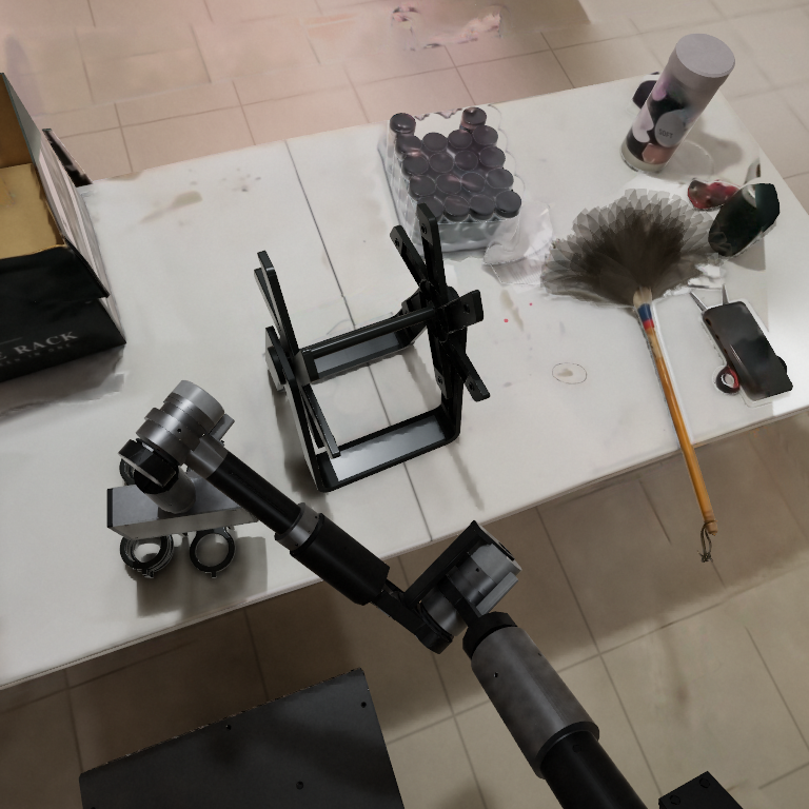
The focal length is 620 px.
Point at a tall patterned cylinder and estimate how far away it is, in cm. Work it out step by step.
Position in the image: (692, 61)
Edges: (653, 87), (699, 117)
Apparent size = sqrt((699 - 653)^2 + (117 - 87)^2) = 55 px
True size ≈ 9.5 cm
Depth = focal length * true size / apparent size = 620 * 9.5 / 55 = 107.1 cm
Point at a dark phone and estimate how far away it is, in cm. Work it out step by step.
Position in the image: (729, 327)
Edges: (721, 305), (772, 397)
Apparent size = sqrt((772 - 721)^2 + (397 - 305)^2) = 105 px
True size ≈ 17.6 cm
Depth = focal length * true size / apparent size = 620 * 17.6 / 105 = 103.9 cm
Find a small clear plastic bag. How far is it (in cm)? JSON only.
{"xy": [496, 252], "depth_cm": 106.6}
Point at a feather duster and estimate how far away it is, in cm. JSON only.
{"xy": [610, 241], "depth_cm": 102.4}
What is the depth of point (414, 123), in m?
1.048
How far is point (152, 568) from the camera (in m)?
0.812
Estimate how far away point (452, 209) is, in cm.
98.9
